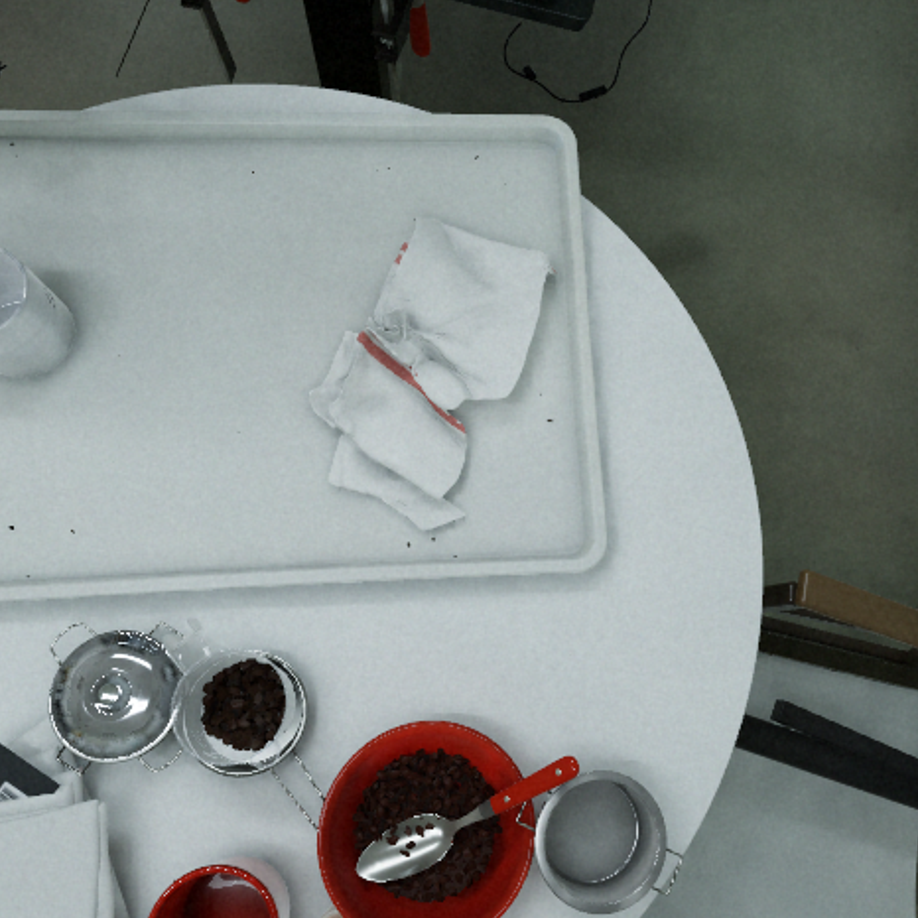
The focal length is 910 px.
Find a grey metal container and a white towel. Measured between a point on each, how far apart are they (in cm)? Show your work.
Grey metal container: at (613, 816), depth ≈ 76.2 cm
White towel: at (458, 351), depth ≈ 80.9 cm
Gap across the image ≈ 41.7 cm
Depth gap = 80.9 - 76.2 = 4.7 cm
Total distance = sqrt(gap across the image^2 + depth gap^2) = sqrt(41.7^2 + 4.7^2) = 42.0 cm
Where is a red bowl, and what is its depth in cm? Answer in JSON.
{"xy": [509, 867], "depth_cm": 70.7}
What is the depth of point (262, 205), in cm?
86.3
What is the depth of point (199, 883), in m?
0.711
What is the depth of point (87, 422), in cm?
79.1
